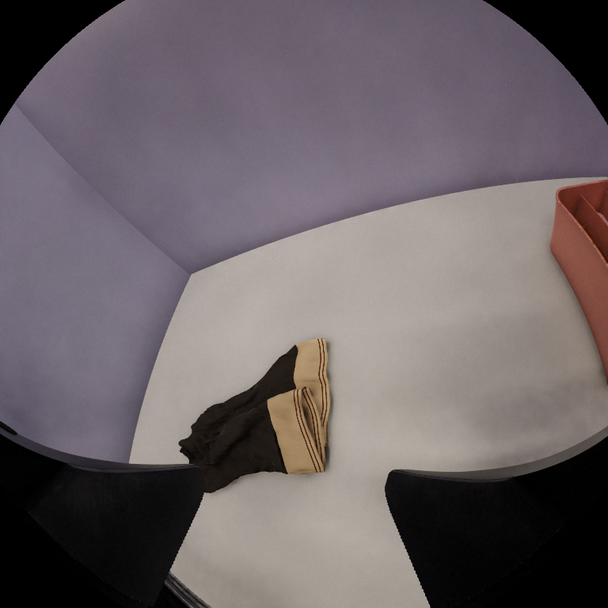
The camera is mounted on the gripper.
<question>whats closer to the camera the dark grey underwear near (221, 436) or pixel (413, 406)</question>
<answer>It's pixel (413, 406).</answer>
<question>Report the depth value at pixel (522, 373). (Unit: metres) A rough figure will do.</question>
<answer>Pixel (522, 373) sits about 0.16 metres away.</answer>
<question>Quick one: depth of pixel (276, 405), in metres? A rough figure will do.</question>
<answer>Depth: 0.25 metres.</answer>
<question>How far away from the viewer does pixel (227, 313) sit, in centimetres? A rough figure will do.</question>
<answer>Estimated at 45 centimetres.</answer>
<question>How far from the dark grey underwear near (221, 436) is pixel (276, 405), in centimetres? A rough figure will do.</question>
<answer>Estimated: 10 centimetres.</answer>
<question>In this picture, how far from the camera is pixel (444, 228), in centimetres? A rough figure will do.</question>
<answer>I'd say 30 centimetres.</answer>
